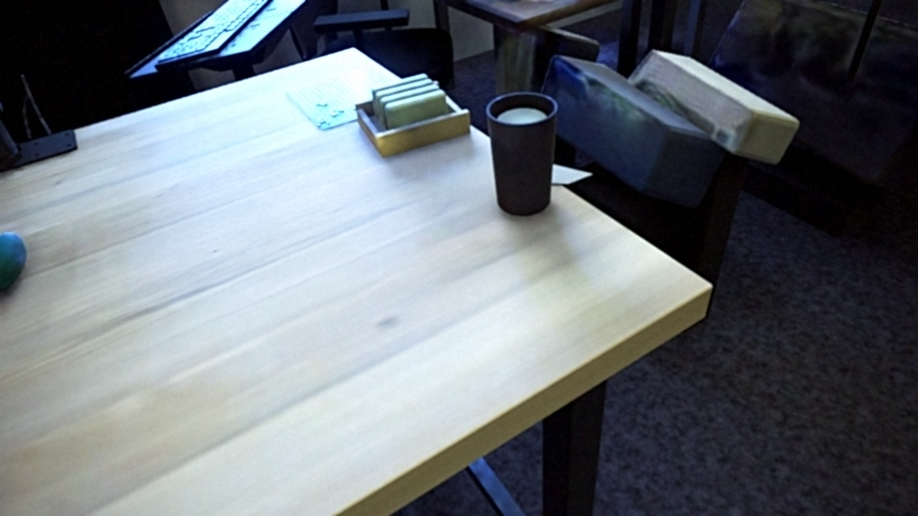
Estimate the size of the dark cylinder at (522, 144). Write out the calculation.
True size ≈ 12.1 cm
Endpoints: (522, 93), (522, 216)
Size in pixels = 216 - 93 = 123 px
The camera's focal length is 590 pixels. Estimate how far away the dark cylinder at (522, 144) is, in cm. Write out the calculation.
Distance from the camera = focal length * true size / size in pixels = 590 * 12.1 / 123 = 58.0 cm
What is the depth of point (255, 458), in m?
0.414
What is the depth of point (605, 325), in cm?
48.1
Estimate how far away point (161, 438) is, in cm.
43.3
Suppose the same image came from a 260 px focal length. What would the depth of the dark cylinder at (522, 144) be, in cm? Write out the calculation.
Distance from the camera = focal length * true size / size in pixels = 260 * 12.1 / 123 = 25.6 cm
